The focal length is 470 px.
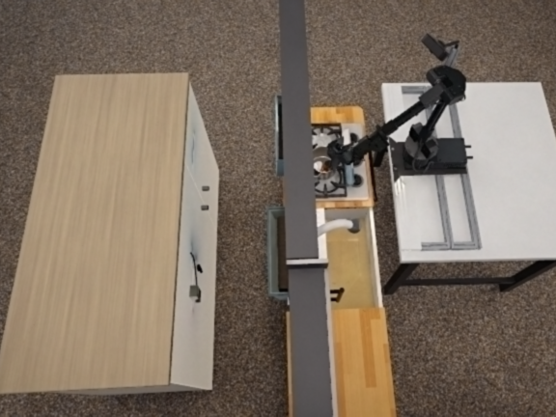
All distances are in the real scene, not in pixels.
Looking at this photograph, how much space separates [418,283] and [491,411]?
552 mm

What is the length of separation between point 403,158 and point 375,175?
617 mm

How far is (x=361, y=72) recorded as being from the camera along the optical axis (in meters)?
2.34

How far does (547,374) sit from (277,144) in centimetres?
139.2

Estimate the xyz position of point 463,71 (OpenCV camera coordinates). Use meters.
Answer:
(0.950, -0.698, 2.324)

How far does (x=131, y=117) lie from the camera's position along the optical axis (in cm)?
144.7

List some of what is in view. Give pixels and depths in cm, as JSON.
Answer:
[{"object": "faucet", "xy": [321, 230], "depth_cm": 121.6}]

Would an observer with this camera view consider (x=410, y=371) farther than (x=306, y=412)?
Yes

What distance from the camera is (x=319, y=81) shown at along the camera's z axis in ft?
7.63

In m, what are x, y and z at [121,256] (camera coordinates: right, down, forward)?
(-0.414, 0.127, 1.276)

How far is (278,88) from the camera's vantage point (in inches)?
91.25

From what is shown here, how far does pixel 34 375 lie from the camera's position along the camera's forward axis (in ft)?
3.83

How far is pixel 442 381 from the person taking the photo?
1.76 metres

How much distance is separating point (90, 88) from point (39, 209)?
0.41 meters

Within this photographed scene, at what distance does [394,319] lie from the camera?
1.86 m

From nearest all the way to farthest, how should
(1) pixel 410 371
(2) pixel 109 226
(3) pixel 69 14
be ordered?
(2) pixel 109 226, (1) pixel 410 371, (3) pixel 69 14

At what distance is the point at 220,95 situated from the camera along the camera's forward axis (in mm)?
2312

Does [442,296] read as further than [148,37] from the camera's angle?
No
